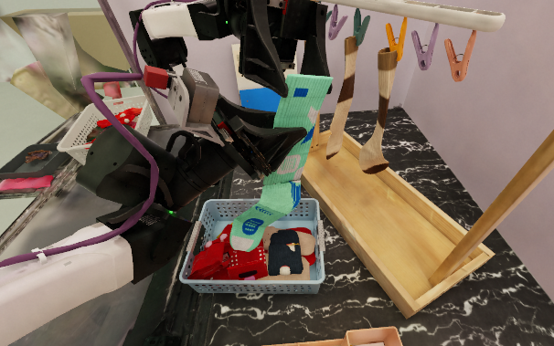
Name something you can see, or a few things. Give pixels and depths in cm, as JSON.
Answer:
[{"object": "wooden rack", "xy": [406, 222], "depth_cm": 61.8}, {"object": "mint green socks", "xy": [305, 102], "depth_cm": 33.7}, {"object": "red socks", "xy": [213, 258], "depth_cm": 49.7}, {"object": "dark grey sock", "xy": [283, 260], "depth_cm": 52.8}, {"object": "blue plastic basket", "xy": [298, 221], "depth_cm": 65.8}]

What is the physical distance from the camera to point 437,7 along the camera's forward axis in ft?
1.027

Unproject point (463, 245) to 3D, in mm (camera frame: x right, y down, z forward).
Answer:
(317, 121, 390)

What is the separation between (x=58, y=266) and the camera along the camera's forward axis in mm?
222

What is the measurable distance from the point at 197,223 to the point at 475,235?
1.797 ft

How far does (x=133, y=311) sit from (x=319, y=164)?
0.619 meters

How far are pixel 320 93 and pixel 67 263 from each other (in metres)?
0.332

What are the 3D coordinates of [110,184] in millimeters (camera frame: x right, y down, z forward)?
(-155, 11, 236)

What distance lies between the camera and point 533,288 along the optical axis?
484mm

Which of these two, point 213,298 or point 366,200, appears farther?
point 366,200

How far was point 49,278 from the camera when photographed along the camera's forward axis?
0.213m

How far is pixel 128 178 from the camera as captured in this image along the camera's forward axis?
24.3cm

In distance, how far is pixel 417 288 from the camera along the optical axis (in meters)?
0.503

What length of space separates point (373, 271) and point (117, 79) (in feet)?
1.829

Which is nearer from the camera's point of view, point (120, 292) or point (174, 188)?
point (174, 188)

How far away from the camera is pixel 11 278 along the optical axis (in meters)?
0.203

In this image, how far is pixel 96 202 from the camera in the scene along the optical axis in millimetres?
787

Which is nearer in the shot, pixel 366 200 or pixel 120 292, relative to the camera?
pixel 120 292
